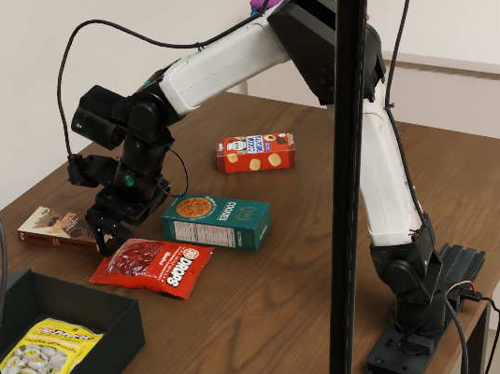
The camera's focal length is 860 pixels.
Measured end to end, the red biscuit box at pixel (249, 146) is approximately 0.5 ft.
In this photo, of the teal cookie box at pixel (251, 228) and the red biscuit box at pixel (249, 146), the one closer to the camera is the teal cookie box.
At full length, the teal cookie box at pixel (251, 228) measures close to 0.6 ft.
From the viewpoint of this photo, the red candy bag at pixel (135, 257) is 4.3 ft away.
